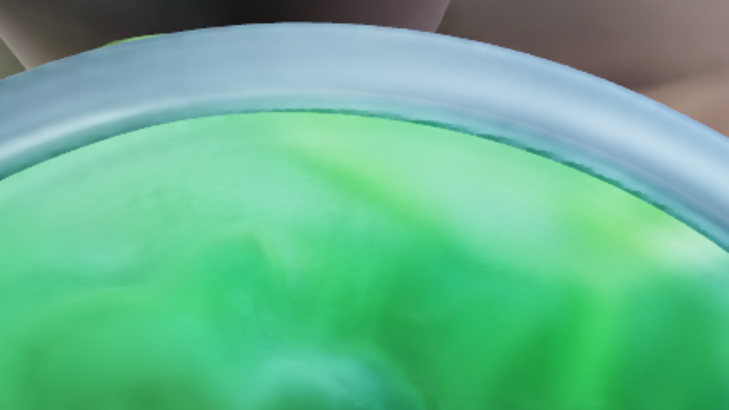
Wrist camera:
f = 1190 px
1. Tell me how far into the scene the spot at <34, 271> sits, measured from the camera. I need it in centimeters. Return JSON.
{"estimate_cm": 22.2}
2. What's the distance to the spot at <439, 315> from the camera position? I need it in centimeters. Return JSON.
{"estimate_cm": 27.0}
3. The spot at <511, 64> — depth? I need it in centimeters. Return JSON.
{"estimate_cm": 20.1}
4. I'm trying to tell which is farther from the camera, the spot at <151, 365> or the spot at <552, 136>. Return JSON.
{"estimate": "spot at <151, 365>"}
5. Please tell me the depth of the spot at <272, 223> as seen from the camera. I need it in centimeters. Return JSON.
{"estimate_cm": 24.1}
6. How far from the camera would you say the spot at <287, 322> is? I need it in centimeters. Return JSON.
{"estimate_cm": 29.2}
